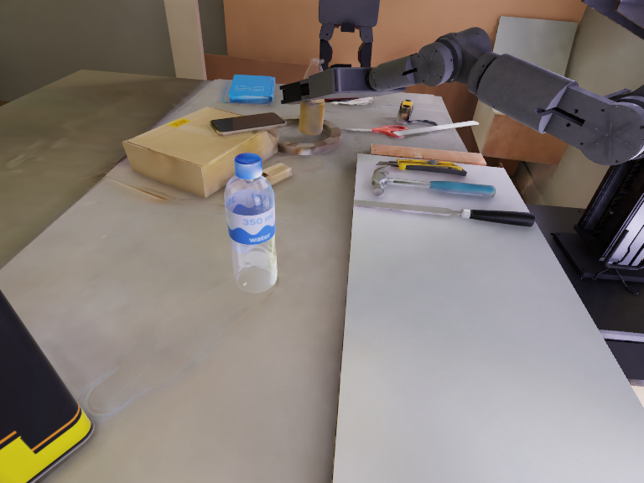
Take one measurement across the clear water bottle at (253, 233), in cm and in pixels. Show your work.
Actual span ≈ 6.0 cm
Edge pixels: (229, 234), (274, 233)
Apparent span = √((274 - 229)² + (234 - 233)²) = 45 px
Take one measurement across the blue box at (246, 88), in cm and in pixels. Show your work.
Actual span ≈ 14.1 cm
Edge pixels: (229, 88), (274, 90)
Apparent span = √((274 - 229)² + (90 - 88)²) = 45 px
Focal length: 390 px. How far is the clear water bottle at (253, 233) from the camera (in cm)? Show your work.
Distance from the camera = focal length · actual span / apparent span = 390 · 6.0 / 45 = 52.0 cm
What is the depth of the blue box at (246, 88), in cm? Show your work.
Distance from the camera = focal length · actual span / apparent span = 390 · 14.1 / 45 = 122.2 cm
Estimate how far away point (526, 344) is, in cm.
50.0
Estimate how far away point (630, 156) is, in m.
0.468
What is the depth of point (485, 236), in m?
0.685
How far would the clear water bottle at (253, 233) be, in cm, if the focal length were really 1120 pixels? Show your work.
Distance from the camera = focal length · actual span / apparent span = 1120 · 6.0 / 45 = 149.3 cm
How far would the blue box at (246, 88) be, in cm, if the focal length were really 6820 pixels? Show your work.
Distance from the camera = focal length · actual span / apparent span = 6820 · 14.1 / 45 = 2136.9 cm
